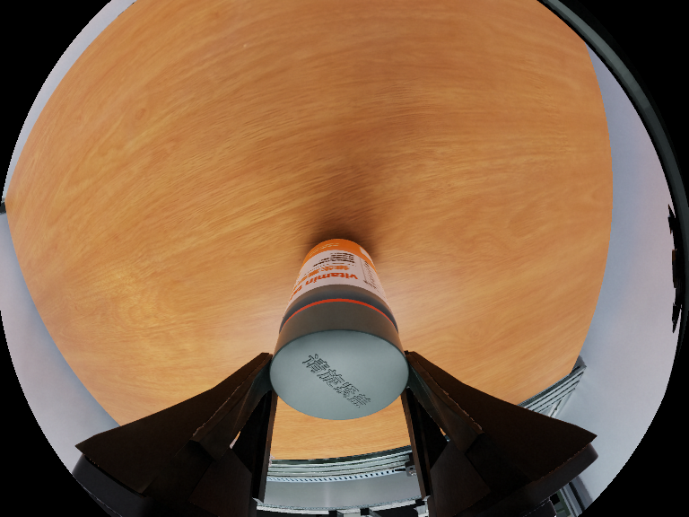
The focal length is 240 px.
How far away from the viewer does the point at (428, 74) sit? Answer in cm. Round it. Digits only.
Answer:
13
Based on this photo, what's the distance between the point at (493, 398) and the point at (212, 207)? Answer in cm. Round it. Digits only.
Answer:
20
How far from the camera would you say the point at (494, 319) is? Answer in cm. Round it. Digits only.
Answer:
21
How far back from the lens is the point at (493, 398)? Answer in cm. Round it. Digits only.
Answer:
4
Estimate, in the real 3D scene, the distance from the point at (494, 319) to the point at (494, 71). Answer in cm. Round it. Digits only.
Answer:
24
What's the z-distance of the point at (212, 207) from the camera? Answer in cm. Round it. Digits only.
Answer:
16
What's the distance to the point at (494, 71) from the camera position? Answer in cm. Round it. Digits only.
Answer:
13
